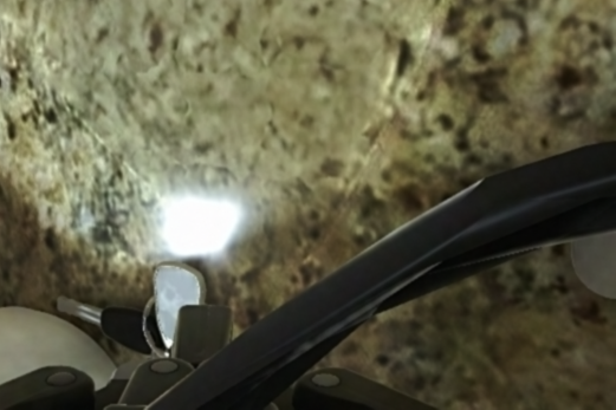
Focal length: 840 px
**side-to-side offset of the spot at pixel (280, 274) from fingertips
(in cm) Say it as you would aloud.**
right by two centimetres

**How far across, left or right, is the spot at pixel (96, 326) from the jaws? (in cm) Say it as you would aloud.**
left by five centimetres

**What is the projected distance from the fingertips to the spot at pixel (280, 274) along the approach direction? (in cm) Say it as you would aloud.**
nine centimetres

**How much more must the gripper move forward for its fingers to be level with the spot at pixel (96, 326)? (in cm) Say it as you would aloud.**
fourteen centimetres

